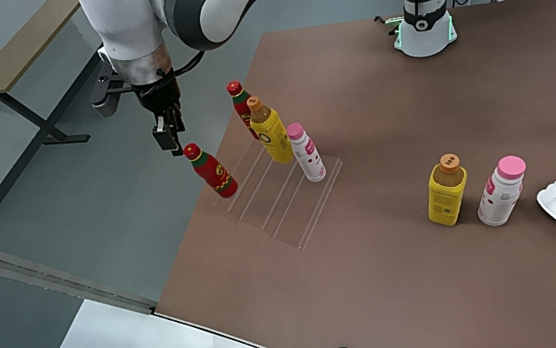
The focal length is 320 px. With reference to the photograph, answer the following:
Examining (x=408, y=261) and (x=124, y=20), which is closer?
(x=124, y=20)

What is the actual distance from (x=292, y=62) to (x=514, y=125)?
2.580 feet

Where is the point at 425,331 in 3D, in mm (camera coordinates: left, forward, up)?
(-301, 650, -320)

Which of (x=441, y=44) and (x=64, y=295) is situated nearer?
(x=441, y=44)

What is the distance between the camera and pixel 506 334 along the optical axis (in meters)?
0.60

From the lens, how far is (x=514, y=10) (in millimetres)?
1005

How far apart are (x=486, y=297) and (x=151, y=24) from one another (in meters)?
0.79

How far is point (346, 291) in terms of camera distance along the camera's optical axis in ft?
2.45

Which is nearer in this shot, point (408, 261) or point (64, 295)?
point (408, 261)

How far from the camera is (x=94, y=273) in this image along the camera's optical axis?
80.47 inches

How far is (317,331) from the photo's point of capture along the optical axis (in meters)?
0.72

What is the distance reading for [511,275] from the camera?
647mm

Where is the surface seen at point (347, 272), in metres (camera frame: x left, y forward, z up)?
(-0.166, 0.767, -0.237)

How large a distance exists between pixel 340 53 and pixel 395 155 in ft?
1.69

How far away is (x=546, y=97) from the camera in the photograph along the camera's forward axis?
0.82 meters

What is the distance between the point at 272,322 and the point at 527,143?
75.6 centimetres

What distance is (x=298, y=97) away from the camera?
1152mm
